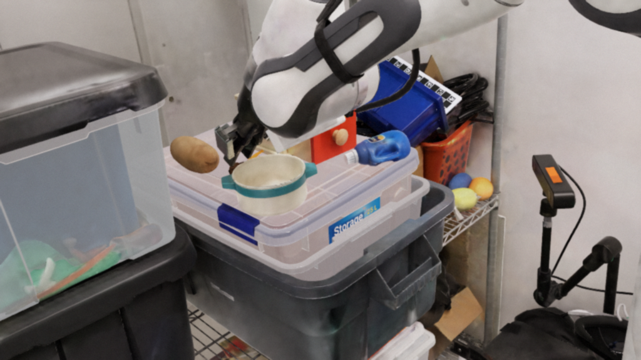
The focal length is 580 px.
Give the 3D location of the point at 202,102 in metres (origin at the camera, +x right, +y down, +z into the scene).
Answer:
(-0.445, -0.292, 2.195)

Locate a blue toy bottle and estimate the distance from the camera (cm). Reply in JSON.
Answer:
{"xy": [373, 148], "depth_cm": 106.9}

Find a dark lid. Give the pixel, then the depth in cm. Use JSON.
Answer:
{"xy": [48, 80], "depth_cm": 89.8}

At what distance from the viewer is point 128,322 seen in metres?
0.981

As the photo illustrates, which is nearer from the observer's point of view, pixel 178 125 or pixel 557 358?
pixel 557 358

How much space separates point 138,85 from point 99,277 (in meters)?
0.326

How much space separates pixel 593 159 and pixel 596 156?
13mm

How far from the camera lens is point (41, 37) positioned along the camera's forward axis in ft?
5.653

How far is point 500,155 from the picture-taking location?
1580mm

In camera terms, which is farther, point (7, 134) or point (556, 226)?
point (556, 226)

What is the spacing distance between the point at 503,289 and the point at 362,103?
128.9 centimetres

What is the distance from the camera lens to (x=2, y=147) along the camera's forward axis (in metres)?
0.722

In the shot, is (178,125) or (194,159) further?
(178,125)

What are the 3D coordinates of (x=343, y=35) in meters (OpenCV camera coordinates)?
(0.024, -0.148, 0.595)

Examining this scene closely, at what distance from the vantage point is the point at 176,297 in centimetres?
103.1

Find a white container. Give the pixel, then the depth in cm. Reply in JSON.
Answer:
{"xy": [267, 174], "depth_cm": 104.1}

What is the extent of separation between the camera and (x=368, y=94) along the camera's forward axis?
0.749 m

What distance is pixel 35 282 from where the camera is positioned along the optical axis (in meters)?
0.854

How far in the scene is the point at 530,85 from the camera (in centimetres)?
152.1

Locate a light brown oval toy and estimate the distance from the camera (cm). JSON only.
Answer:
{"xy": [197, 159], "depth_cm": 108.9}

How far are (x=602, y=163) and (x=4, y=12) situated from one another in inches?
65.55
